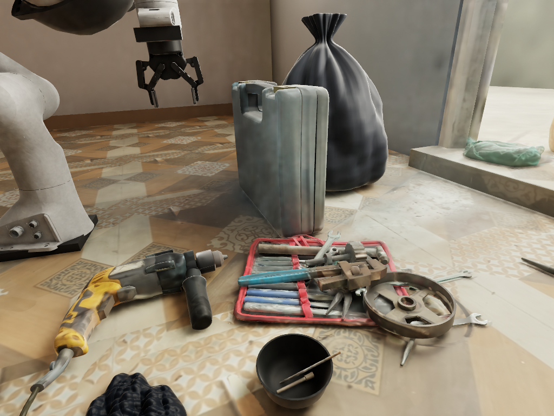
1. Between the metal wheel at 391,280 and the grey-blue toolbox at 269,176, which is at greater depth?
the grey-blue toolbox
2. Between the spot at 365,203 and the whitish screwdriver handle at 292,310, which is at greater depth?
the spot at 365,203
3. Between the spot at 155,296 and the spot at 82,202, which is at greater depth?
the spot at 82,202
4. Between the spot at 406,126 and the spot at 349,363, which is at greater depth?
the spot at 406,126
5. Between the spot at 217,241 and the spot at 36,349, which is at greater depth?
the spot at 217,241
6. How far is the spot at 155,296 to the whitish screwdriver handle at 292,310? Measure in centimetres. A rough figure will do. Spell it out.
twenty-six centimetres
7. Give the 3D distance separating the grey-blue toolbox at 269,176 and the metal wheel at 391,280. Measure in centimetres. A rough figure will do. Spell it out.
thirty-seven centimetres
